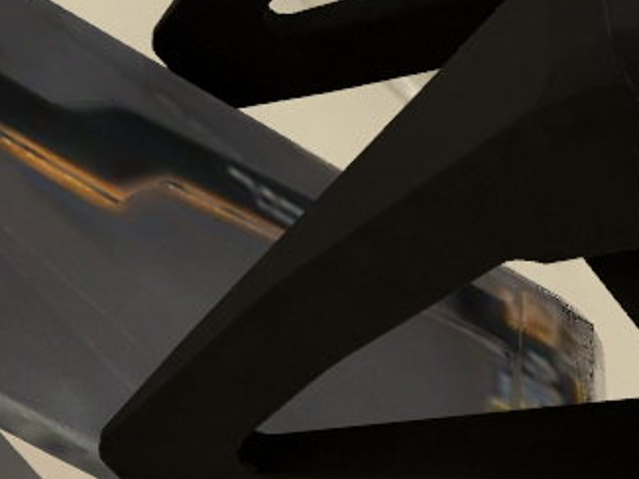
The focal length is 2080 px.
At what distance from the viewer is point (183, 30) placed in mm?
274

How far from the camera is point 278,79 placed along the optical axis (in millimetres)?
279

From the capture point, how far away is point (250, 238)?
26.5 centimetres

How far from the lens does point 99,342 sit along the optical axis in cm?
23.3

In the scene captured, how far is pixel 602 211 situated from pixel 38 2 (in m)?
0.119

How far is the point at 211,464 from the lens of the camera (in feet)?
0.704

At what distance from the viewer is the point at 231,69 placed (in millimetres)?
278

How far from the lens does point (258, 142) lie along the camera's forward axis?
281 mm

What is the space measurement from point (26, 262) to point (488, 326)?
0.075m

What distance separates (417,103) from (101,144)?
0.078m

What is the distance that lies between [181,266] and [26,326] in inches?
1.18

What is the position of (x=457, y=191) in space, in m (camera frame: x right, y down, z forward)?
(0.011, -0.004, 0.174)

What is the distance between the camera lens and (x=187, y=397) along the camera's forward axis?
0.207 m

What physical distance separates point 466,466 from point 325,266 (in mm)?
32

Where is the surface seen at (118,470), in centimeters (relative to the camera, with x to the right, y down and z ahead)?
(-2.1, 2.4, 21.8)

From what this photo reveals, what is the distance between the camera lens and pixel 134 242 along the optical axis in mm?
249

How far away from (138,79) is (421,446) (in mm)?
81

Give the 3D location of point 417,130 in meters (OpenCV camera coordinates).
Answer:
(0.009, -0.010, 0.183)
